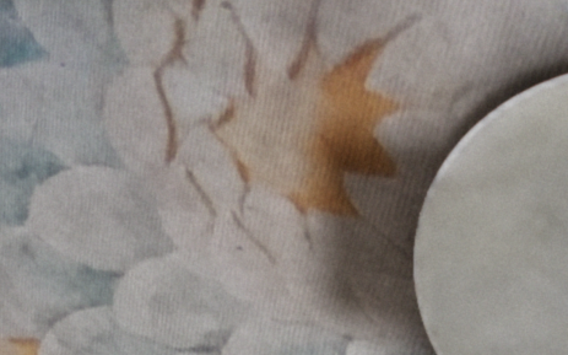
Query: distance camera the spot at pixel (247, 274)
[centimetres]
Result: roughly 29.2 cm
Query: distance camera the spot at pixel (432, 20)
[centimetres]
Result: roughly 23.2 cm
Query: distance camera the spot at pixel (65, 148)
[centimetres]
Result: roughly 32.0 cm
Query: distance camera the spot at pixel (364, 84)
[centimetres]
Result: roughly 24.8 cm
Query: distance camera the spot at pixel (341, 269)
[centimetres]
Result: roughly 27.1 cm
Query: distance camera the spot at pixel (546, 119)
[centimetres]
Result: roughly 19.3 cm
